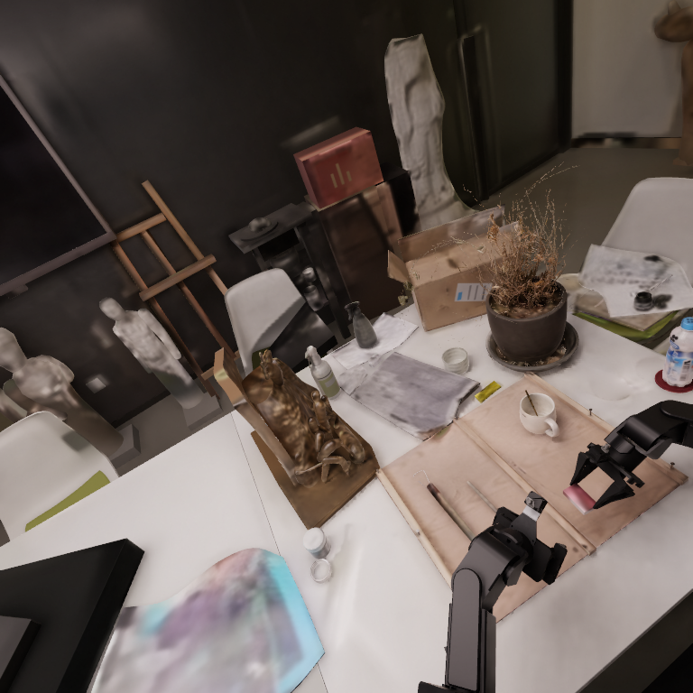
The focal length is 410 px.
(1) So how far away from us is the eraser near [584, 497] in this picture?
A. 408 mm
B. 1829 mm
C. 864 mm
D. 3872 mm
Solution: C
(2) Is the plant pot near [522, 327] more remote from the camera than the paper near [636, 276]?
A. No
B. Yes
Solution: A
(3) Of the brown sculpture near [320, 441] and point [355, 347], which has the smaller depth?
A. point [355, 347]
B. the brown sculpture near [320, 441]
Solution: B
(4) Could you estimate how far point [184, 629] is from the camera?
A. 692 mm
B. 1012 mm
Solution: B
